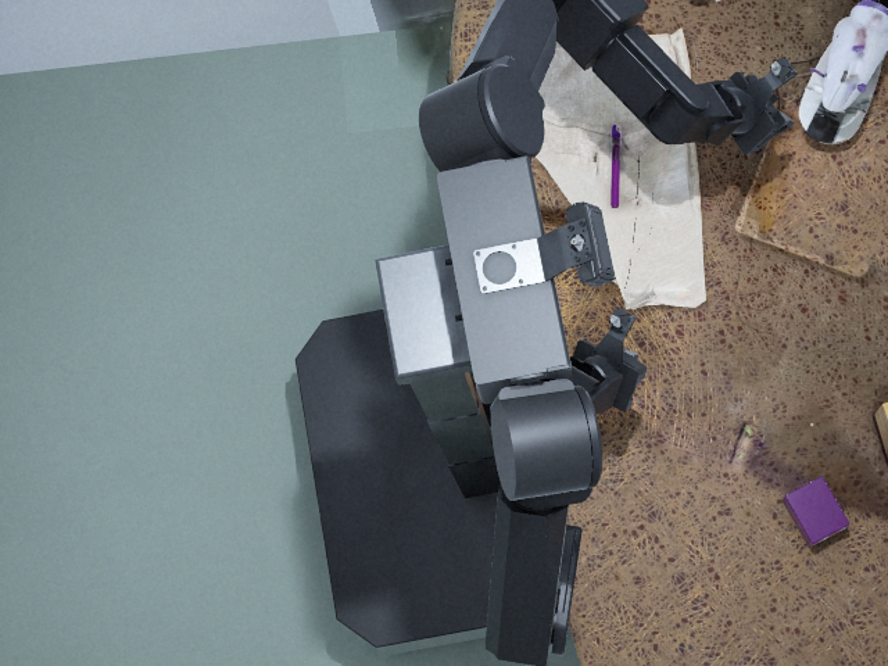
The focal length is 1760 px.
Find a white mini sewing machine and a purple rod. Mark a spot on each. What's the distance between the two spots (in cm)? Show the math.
White mini sewing machine: pixel (844, 99), depth ~ 255.4 cm
Purple rod: pixel (615, 136), depth ~ 273.0 cm
Offset across the image ~ 31.8 cm
Depth offset = 273.0 - 255.4 = 17.6 cm
Distance = sqrt(offset across the image**2 + depth offset**2) = sqrt(31.8**2 + 17.6**2) = 36.3 cm
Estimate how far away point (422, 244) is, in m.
3.510
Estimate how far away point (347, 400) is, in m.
3.203
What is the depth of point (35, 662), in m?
3.380
